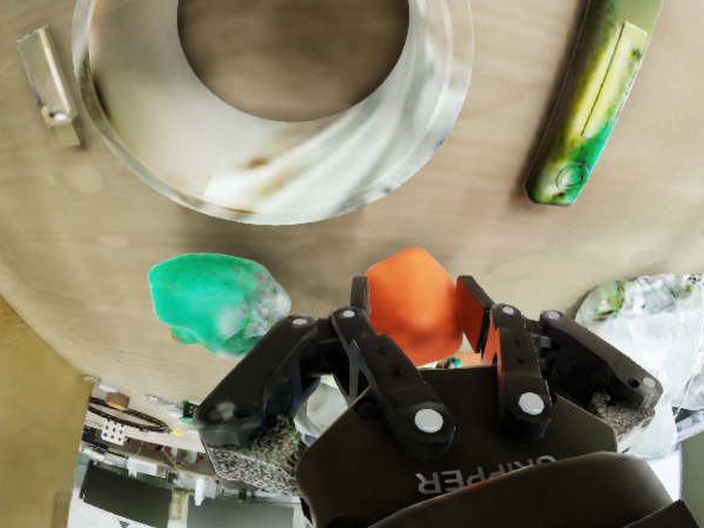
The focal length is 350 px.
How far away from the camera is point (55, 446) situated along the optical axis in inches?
11.50

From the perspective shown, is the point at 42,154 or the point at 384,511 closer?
the point at 384,511

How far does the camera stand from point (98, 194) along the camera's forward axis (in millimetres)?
143

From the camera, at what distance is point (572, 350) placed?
0.102 meters

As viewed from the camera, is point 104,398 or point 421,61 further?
point 104,398

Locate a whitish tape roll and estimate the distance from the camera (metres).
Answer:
[121,89], 0.068 metres

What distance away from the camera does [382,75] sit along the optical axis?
108 millimetres

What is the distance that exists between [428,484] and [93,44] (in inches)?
4.60

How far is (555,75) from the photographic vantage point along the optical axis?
0.331 ft

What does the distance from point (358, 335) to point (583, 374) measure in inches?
3.12

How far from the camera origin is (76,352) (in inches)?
12.54

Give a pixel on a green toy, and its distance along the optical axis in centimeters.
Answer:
[212, 307], 14.9 centimeters

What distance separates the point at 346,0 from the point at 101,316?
0.292m

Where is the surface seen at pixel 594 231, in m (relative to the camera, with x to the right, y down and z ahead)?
(0.136, -0.019, 0.164)

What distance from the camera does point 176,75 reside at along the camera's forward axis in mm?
93

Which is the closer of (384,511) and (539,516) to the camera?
(539,516)

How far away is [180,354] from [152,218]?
0.184 meters

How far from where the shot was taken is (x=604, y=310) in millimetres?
189

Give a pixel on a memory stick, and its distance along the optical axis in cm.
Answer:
(43, 69), 8.2 cm

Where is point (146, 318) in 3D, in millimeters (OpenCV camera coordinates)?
(-162, 42, 240)
